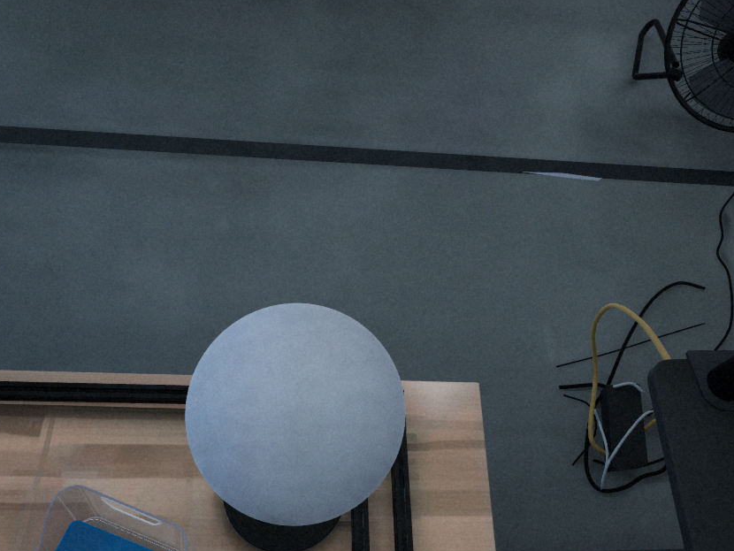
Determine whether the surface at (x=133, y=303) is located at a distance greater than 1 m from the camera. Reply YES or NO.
YES
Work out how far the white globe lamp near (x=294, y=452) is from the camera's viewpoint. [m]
0.5
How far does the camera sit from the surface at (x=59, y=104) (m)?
2.1
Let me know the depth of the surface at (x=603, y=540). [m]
1.7
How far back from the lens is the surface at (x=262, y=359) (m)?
0.5
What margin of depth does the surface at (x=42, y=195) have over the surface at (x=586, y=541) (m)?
0.3
